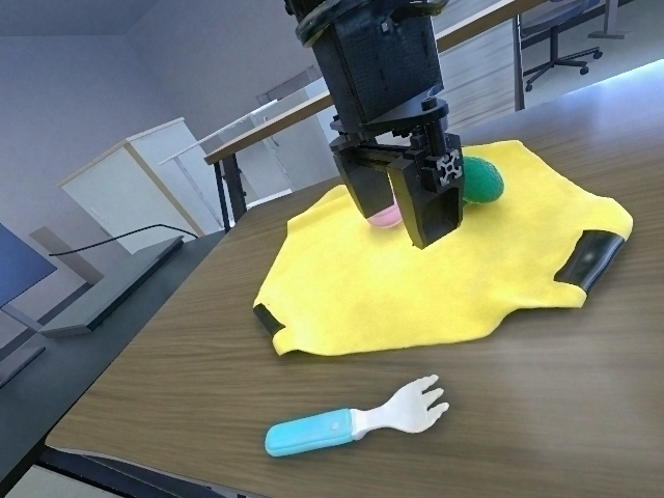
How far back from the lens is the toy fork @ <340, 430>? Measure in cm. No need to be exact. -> 14
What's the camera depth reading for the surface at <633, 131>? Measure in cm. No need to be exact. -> 24
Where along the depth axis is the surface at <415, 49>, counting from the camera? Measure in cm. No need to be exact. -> 12
